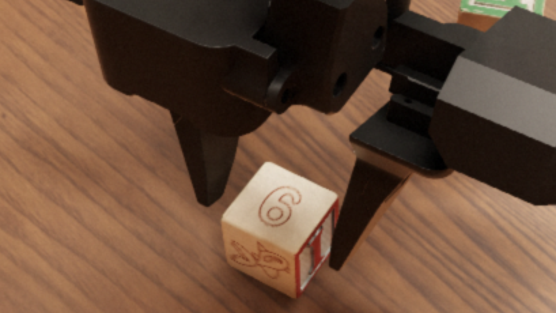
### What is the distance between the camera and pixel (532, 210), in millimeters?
386 mm

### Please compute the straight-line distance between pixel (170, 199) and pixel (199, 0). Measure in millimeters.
168 mm

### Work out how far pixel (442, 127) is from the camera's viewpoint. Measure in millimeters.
270 mm

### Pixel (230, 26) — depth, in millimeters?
233 mm

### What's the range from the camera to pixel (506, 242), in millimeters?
378 mm

